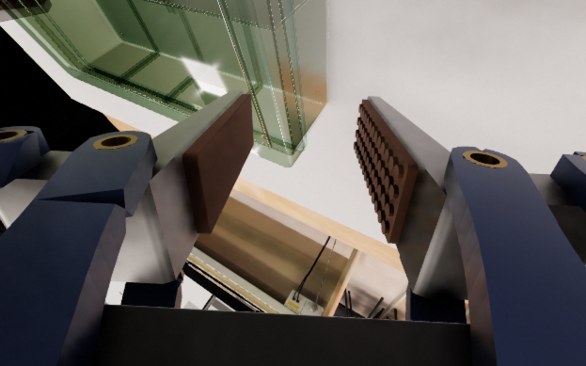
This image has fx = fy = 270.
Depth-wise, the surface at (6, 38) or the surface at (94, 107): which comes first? surface at (94, 107)
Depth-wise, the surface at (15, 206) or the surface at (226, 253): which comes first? surface at (15, 206)
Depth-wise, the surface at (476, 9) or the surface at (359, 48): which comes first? surface at (476, 9)
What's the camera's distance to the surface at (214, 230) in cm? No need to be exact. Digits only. 159
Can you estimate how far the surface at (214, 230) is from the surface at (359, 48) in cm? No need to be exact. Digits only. 159
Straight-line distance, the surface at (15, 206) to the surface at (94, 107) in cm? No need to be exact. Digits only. 48
